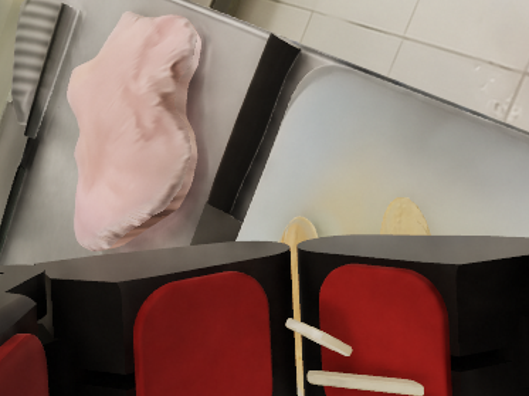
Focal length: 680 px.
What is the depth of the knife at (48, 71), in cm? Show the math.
Physical span: about 13.0 cm
Opposite edges: (27, 136), (71, 5)
Span in pixels = sqrt((71 - 27)^2 + (136 - 5)^2) = 138 px
Distance from the camera = focal length * physical span / span in pixels = 680 * 13.0 / 138 = 64.1 cm
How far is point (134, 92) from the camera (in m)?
0.471
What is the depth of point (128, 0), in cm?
59.0
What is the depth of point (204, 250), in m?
0.158
